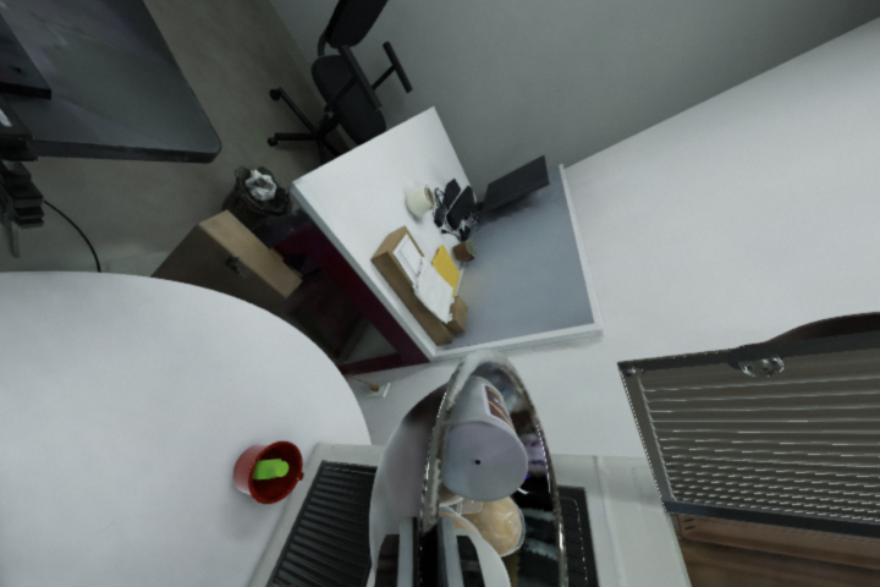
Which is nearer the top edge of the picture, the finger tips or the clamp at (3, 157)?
The clamp at (3, 157) is nearer the top of the picture than the finger tips.
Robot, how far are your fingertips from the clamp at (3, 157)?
Around 15.4 inches to the clamp at (3, 157).
